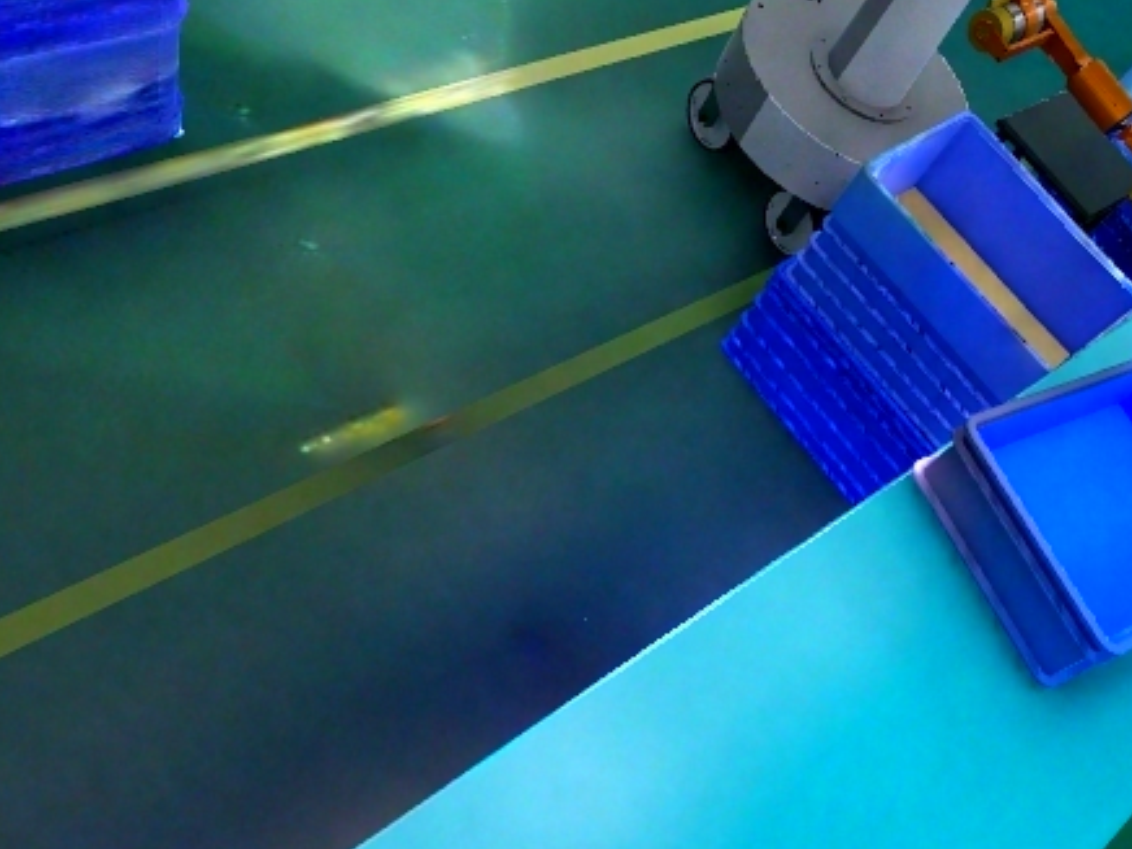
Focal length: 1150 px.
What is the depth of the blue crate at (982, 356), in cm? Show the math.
Actual size ≈ 45.1 cm
Opposite edges: (859, 363), (1049, 195)
Apparent size = √((1049 − 859)² + (363 − 195)²) = 254 px
Depth = focal length × actual size ÷ apparent size = 1150 × 45.1 ÷ 254 = 204.2 cm
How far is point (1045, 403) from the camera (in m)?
1.29
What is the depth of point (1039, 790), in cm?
117.4
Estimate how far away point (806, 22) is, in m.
2.43
